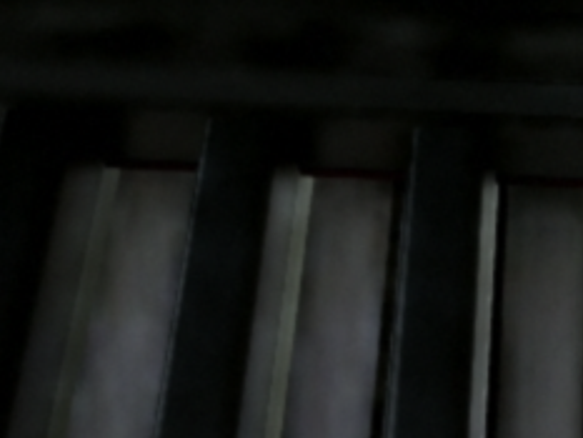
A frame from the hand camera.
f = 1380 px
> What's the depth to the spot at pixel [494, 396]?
21.1 centimeters.
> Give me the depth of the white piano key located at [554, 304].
18.3 centimeters.
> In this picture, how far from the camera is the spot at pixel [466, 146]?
17.6 centimeters.
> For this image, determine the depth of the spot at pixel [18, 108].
18.7 centimeters.
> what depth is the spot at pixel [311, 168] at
19.1 centimeters.
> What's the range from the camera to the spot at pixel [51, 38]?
18.1 centimeters.
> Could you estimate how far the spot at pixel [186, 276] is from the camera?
17.2 centimeters.
